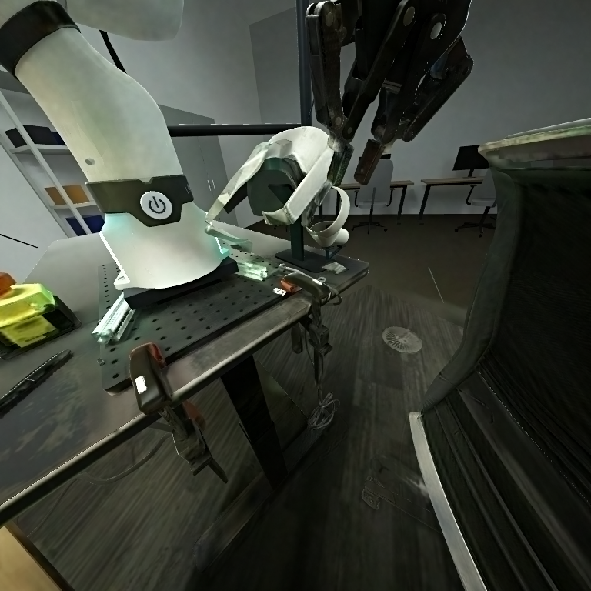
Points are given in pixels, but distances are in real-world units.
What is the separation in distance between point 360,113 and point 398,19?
4.4 cm

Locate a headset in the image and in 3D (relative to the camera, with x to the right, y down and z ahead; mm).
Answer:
(266, 163), at (-49, -224, 322)

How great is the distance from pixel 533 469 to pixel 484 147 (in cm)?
40.3

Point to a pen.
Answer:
(42, 370)

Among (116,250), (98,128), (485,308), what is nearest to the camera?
(98,128)

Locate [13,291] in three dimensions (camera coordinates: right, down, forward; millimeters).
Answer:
(-398, -6, 268)

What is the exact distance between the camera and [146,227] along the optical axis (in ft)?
0.826

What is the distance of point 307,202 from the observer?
0.290 meters

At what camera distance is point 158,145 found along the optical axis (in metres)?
0.232

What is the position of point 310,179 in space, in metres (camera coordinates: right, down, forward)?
(0.022, -0.172, 0.283)

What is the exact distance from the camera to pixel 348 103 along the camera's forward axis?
161 millimetres

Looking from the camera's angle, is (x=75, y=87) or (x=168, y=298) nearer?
(x=75, y=87)

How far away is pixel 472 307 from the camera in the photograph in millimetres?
295

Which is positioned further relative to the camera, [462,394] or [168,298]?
[462,394]

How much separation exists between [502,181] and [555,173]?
2.12 inches

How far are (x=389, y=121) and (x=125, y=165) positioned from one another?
0.282 m

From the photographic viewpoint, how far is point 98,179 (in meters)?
0.222

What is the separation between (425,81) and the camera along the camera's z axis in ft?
0.545

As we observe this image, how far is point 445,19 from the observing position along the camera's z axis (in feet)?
0.397
